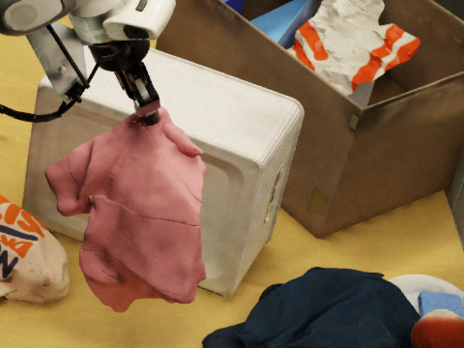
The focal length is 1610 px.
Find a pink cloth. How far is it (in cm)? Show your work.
Pixel: (156, 219)
Endpoints: (109, 130), (179, 303)
Size in pixels = sqrt((179 - 109)^2 + (303 - 130)^2) = 187 px
True size: about 24.6 cm
Depth = focal length * true size / size in pixels = 1610 * 24.6 / 187 = 211.8 cm
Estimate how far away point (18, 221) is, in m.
2.44
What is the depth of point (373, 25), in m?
2.76
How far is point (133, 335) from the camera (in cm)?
237.4
